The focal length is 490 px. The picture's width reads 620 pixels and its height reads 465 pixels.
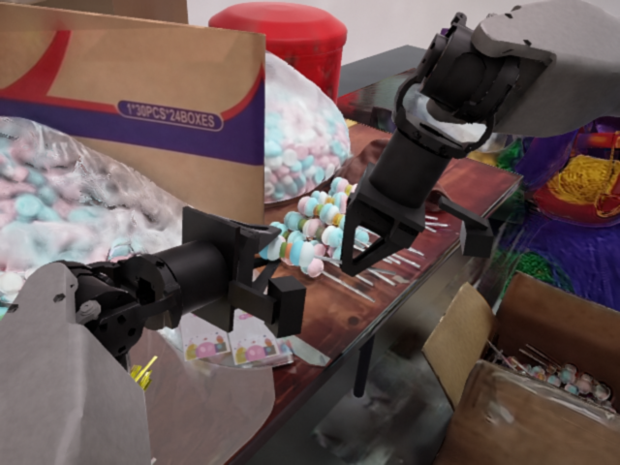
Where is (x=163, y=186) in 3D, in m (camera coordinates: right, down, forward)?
(-0.201, -0.063, 0.677)

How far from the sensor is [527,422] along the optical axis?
31.22 inches

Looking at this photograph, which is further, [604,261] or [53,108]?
[604,261]

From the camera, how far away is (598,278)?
1.532 m

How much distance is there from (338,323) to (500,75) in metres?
0.339

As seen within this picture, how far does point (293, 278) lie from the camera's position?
1.325ft

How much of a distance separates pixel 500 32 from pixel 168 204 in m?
0.447

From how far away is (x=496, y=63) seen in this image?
0.386 m

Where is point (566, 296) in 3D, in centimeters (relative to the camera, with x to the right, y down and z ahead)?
(49.4, 12.4, 95.2)

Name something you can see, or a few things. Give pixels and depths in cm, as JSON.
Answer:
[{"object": "candy skewer", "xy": [292, 223], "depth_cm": 71.5}]

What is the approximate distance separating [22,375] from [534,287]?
0.937 meters

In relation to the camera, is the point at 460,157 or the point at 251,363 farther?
the point at 251,363

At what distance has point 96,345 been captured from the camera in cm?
29.3

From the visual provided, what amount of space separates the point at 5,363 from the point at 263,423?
0.268 meters

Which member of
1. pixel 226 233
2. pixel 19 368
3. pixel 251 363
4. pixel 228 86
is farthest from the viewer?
pixel 228 86

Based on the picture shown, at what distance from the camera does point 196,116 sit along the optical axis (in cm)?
60.6

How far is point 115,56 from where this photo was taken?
1.927 feet

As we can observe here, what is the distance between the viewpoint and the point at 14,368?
0.271 meters
